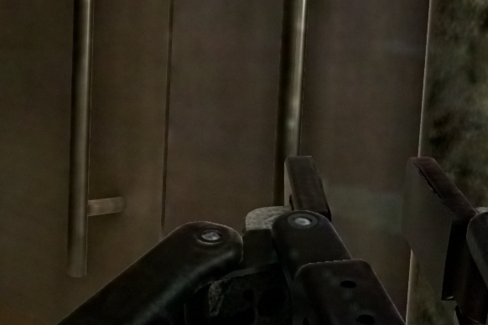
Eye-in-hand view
Question: Please give the horizontal and the vertical move that line up the jaws with the spot at <189, 18>. (in centimetres) Answer in a sentence.
Answer: Shift 5.4 cm left and 2.2 cm up.

Question: Give me the fingertip distance to the spot at <324, 74>. (in centimetres) Answer in a sentence.
Answer: It's 9.5 cm.

Question: how far is the spot at <189, 18> in front of gripper along the direction its pointing
(in centimetres) Tell me briefly.
Answer: 14.8 cm or so.

